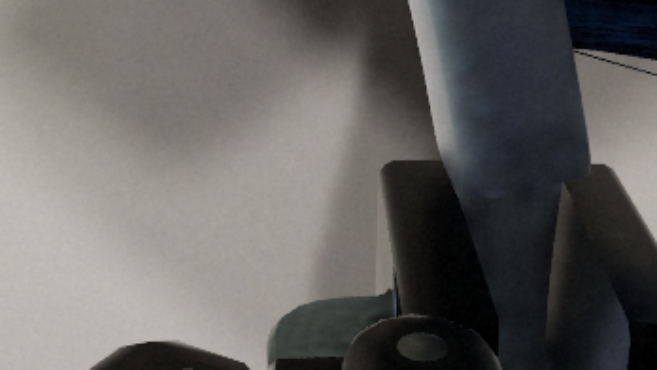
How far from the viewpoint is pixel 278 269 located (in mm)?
262

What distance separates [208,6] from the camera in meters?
0.244

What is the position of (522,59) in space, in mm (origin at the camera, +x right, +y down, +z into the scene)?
(17, -11, 140)

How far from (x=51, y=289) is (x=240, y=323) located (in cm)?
3.1

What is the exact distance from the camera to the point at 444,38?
0.140 m

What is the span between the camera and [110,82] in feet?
0.814

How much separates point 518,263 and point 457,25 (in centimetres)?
3.0

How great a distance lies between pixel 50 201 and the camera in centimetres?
25.5

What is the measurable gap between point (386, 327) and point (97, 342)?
145mm

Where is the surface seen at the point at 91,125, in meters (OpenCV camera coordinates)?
(-0.037, -0.009, 0.251)

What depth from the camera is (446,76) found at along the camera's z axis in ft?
0.469

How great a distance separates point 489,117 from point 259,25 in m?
0.107

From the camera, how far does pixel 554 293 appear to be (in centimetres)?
16.6

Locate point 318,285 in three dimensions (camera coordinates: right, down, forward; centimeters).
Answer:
(-0.2, 1.6, 26.4)

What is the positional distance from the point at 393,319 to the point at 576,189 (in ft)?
0.124

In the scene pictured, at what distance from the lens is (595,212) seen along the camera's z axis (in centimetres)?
15.5

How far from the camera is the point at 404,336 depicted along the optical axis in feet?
0.416
